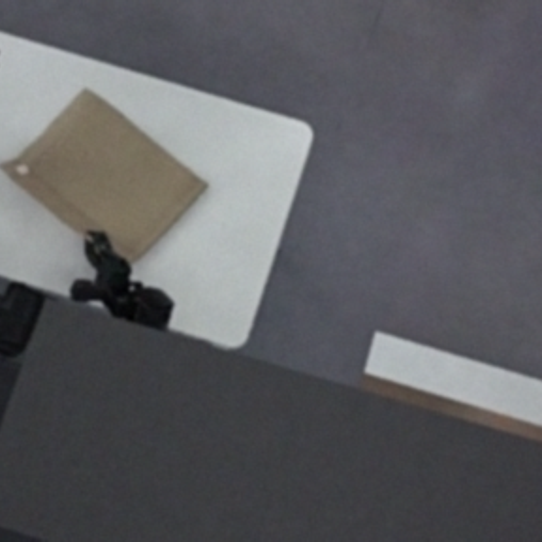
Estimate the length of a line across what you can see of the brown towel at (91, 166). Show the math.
Real size ≈ 40.2 cm
Endpoints: (45, 129), (168, 229)
Size in pixels = √((168 − 45)² + (229 − 129)²) = 159 px
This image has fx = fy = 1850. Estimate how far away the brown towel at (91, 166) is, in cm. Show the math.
Distance from the camera = focal length × real size / size in pixels = 1850 × 40.2 / 159 = 467.7 cm
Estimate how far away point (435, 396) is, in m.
5.13
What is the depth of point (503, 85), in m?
5.43
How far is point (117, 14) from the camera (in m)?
5.52
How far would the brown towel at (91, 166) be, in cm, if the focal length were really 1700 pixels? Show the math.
Distance from the camera = focal length × real size / size in pixels = 1700 × 40.2 / 159 = 429.8 cm
